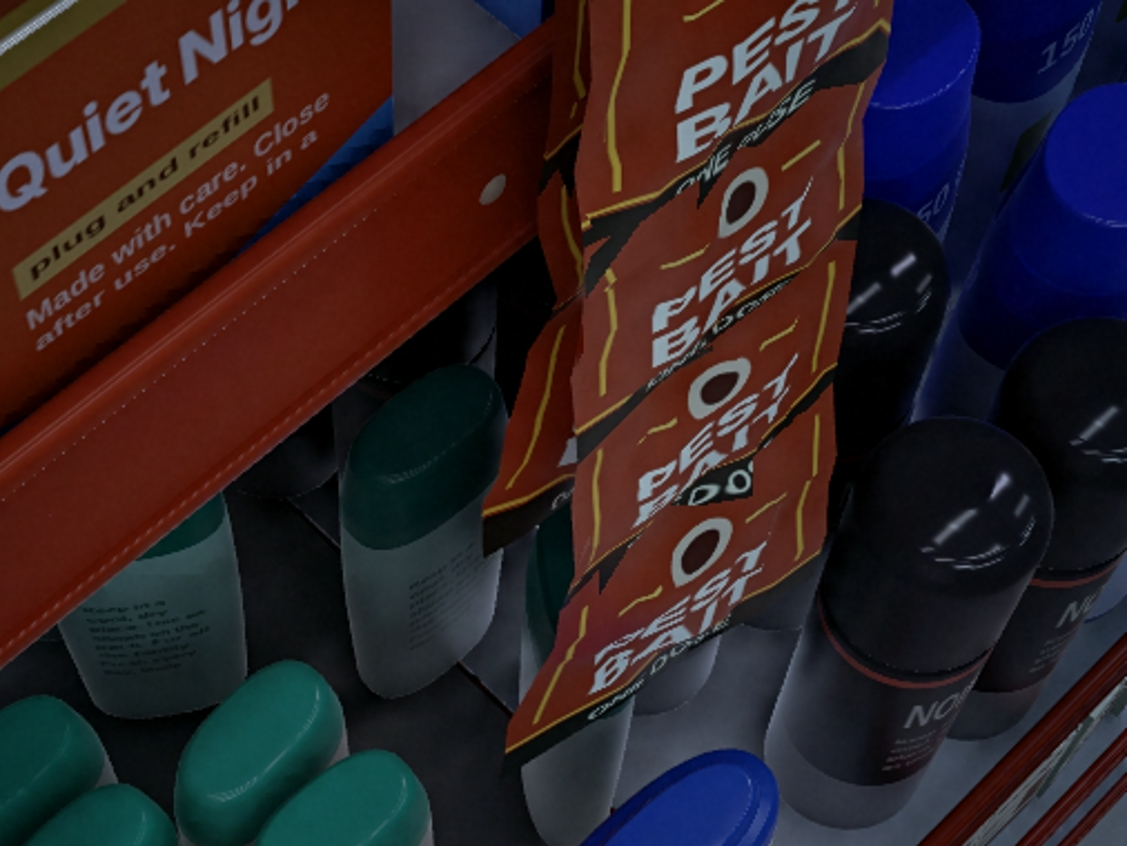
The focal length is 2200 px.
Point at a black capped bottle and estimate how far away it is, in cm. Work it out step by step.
Location: (923, 644)
Endpoints: (819, 582), (984, 664)
Size in the image = √((984 − 819)² + (664 − 582)²) = 184 px
Real size ≈ 4.5 cm
Distance = focal length × real size / size in the image = 2200 × 4.5 / 184 = 53.8 cm
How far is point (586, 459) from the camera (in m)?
0.400
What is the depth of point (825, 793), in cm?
62.2
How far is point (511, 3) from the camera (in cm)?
36.7
